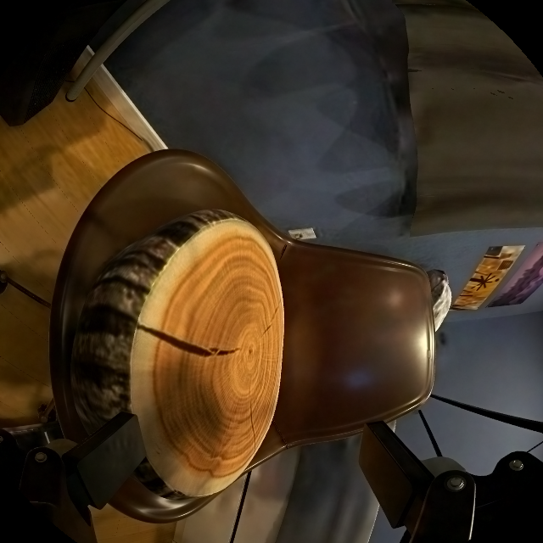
**please estimate depth for the log print round cushion seen at x=159, y=344**
5.7 inches

**Let me know whether point x=219, y=412 is farther from the camera than 20 inches.**
no

**What's the distance to point x=353, y=480 from the camera position?**
20.4 inches

